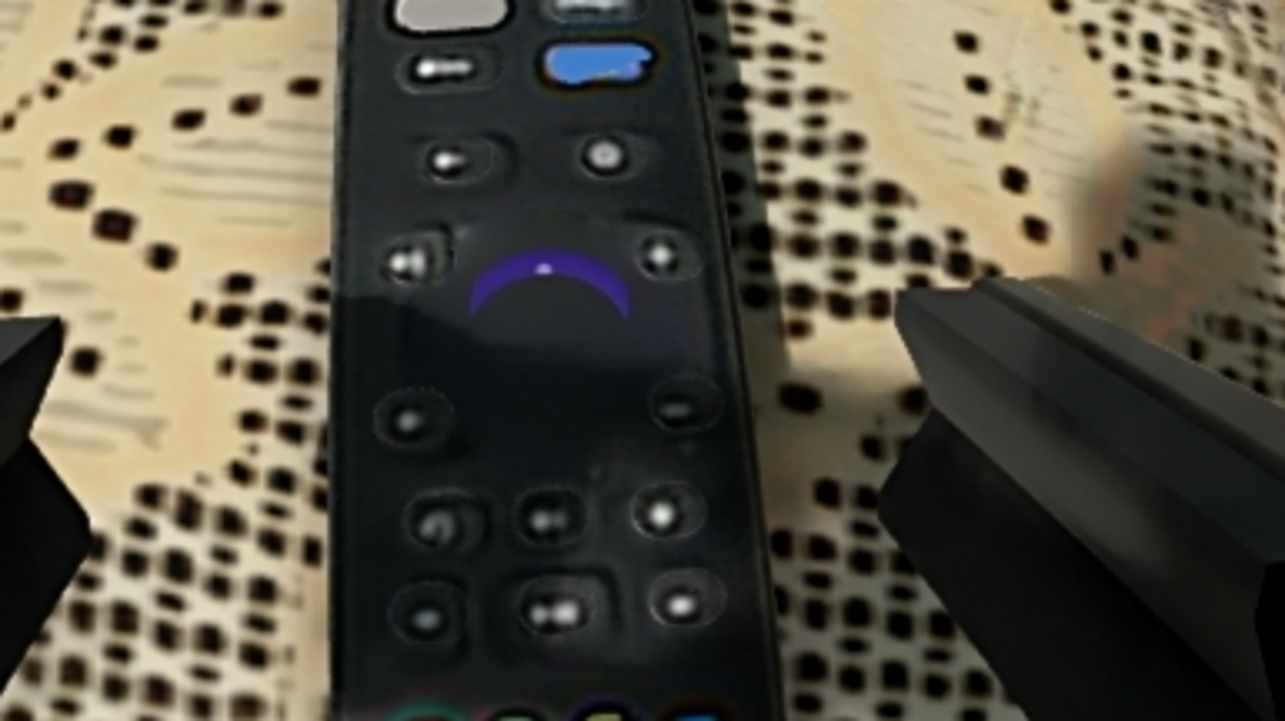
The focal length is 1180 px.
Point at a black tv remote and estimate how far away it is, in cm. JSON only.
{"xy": [562, 502], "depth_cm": 13.1}
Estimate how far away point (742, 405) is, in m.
0.14
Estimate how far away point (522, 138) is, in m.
0.15
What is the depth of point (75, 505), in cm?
9.9
